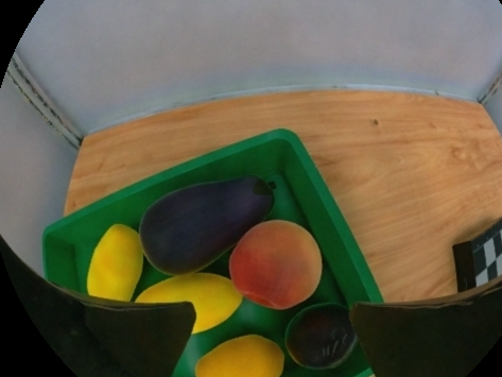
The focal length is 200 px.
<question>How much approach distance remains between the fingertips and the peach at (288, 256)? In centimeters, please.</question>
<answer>4.2 centimeters</answer>
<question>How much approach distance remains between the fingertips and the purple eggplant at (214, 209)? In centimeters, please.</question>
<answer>7.0 centimeters</answer>
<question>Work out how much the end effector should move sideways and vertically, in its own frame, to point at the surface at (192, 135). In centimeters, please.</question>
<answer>11.5 centimeters to the left / 8.8 centimeters up</answer>
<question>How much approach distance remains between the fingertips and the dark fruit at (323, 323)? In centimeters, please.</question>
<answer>2.4 centimeters</answer>
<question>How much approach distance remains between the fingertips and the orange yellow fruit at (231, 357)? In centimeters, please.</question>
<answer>1.0 centimeters</answer>
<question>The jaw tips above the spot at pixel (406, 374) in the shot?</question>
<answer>yes</answer>
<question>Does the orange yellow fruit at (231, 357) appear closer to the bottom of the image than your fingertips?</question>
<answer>yes</answer>
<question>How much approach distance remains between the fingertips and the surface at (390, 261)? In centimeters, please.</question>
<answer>9.5 centimeters</answer>
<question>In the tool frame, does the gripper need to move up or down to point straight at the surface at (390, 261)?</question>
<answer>down</answer>
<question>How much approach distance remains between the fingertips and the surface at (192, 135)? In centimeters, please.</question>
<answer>19.8 centimeters</answer>
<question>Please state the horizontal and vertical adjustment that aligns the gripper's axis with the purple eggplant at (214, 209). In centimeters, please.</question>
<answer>4.5 centimeters to the left / 2.6 centimeters up</answer>
